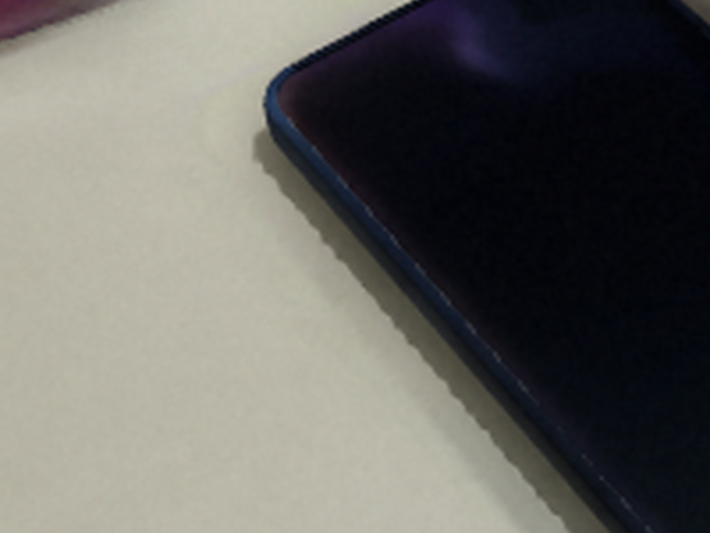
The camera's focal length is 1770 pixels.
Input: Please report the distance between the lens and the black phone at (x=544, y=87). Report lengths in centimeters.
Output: Looks like 34.2cm.
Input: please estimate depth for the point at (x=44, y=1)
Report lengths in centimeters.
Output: Maybe 37.7cm.
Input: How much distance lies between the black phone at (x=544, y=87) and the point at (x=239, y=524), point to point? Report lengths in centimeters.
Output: Straight line: 10.4cm.
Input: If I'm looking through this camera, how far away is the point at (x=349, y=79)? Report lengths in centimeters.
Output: Maybe 34.9cm.
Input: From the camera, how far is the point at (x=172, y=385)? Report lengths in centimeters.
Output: I'd estimate 32.2cm.
